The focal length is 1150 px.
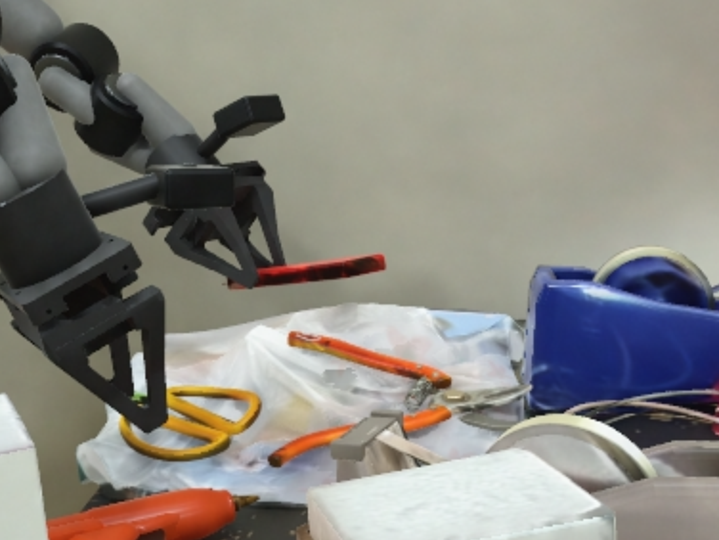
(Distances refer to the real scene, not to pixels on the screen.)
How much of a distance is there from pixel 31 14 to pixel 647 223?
1.970ft

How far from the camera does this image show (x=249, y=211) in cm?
96.2

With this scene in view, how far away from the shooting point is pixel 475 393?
2.660ft

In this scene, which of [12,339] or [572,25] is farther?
[12,339]

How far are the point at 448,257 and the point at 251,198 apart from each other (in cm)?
26.3

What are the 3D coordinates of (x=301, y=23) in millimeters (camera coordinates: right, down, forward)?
(-57, -238, 1112)

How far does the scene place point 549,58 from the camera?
3.592 ft

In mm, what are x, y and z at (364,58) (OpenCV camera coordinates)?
(4, -204, 1113)

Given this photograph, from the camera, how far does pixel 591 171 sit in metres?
1.113

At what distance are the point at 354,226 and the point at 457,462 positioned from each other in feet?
2.515

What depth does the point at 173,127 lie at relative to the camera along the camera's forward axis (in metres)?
0.958

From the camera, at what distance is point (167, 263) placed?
1178 mm

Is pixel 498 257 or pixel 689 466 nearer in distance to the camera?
pixel 689 466

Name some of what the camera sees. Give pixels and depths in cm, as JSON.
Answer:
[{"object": "blue tape dispenser", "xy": [612, 339], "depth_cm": 85.0}, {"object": "red box cutter", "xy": [352, 265], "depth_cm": 86.9}]

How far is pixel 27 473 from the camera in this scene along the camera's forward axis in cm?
42.9

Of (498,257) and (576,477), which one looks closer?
(576,477)

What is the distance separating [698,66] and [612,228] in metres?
0.170

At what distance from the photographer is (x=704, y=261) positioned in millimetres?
1120
